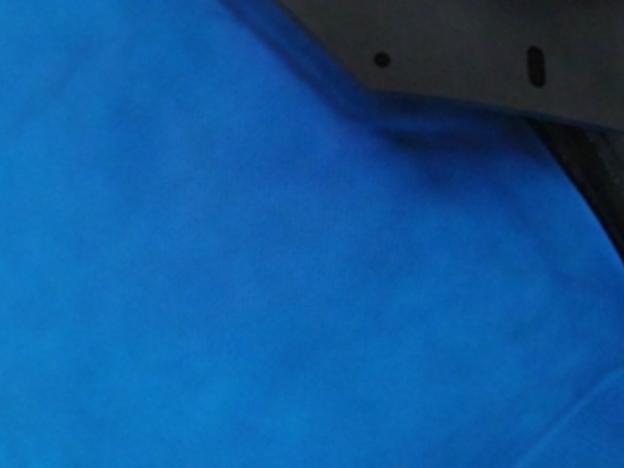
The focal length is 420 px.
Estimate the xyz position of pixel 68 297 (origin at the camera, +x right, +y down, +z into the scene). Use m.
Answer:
(-0.087, 0.023, 0.131)

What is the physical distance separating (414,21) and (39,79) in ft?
0.419

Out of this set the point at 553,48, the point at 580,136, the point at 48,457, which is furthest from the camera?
the point at 48,457

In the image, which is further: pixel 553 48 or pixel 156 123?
pixel 156 123

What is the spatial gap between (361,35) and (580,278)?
0.384 ft

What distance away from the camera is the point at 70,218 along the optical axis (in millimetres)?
128

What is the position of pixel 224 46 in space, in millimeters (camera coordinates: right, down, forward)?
(-29, -61, 126)

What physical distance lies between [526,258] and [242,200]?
101 mm

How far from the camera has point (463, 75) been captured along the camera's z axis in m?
0.087

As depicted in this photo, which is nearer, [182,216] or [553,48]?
[553,48]

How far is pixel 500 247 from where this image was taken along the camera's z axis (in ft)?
0.450

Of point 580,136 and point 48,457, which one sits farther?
point 48,457

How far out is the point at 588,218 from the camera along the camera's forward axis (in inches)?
4.79

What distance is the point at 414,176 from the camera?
0.437ft

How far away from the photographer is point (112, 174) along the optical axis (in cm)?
12.8

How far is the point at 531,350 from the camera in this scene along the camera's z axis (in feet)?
0.469

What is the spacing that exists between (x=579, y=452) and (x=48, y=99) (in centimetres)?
26.8

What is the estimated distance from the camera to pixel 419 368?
0.141m

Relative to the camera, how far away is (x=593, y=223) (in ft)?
0.399

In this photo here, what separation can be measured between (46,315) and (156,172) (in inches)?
2.71

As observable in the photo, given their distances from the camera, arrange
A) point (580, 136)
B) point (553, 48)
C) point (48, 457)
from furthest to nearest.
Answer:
1. point (48, 457)
2. point (580, 136)
3. point (553, 48)

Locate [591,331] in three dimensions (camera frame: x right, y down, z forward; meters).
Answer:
(0.112, 0.040, 0.140)

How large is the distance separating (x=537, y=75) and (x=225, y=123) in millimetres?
92
